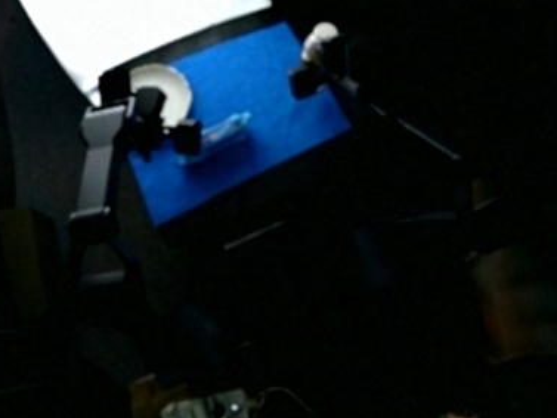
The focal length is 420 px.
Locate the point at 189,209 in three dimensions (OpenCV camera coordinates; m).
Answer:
(-0.187, -0.001, 0.871)

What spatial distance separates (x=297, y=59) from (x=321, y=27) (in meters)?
0.263

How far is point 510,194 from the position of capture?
50.1 cm

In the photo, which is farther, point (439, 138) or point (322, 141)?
point (322, 141)

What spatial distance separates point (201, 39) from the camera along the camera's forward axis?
3.255ft

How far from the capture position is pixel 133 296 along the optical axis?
17.23 inches

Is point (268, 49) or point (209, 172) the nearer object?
point (209, 172)

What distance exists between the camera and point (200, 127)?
0.705 metres

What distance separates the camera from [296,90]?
29.16 inches

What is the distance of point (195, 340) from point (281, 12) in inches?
32.87

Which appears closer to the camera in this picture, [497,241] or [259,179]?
[497,241]

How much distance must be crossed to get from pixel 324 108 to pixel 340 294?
1.861 ft

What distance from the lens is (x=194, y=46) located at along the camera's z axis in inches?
38.78

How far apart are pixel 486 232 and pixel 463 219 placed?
0.122ft

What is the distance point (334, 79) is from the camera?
28.42 inches

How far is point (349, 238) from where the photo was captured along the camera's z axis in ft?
3.000

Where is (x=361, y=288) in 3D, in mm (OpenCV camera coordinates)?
(201, 191, 986)
